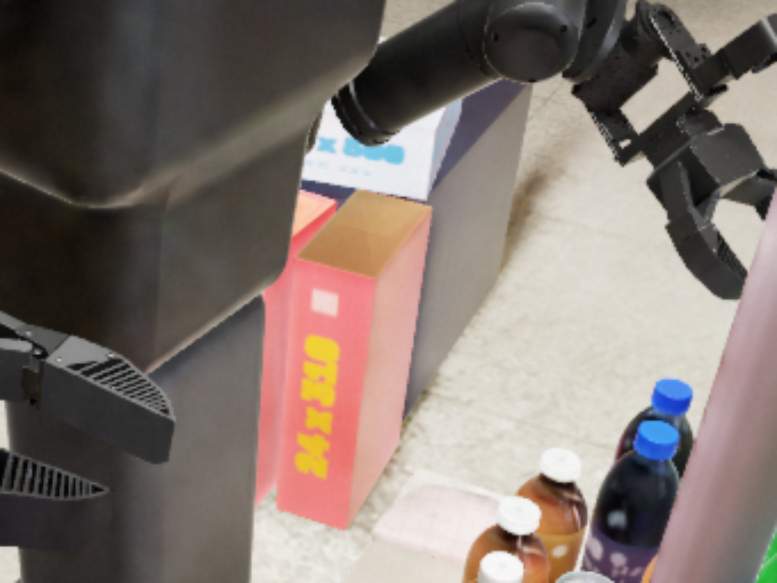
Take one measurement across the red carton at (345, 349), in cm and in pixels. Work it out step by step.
Real span ≈ 52.7 cm
Opposite edges: (321, 523), (368, 192)
Span in the image = √((368 − 321)² + (523 − 192)²) = 334 px
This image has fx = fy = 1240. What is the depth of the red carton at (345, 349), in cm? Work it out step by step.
Distance = focal length × real span ÷ span in the image = 1240 × 52.7 ÷ 334 = 195.7 cm
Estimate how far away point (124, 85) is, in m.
0.63
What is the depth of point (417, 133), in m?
1.87
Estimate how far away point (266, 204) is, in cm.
85.7
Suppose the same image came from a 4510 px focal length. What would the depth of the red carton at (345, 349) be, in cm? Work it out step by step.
Distance = focal length × real span ÷ span in the image = 4510 × 52.7 ÷ 334 = 711.6 cm
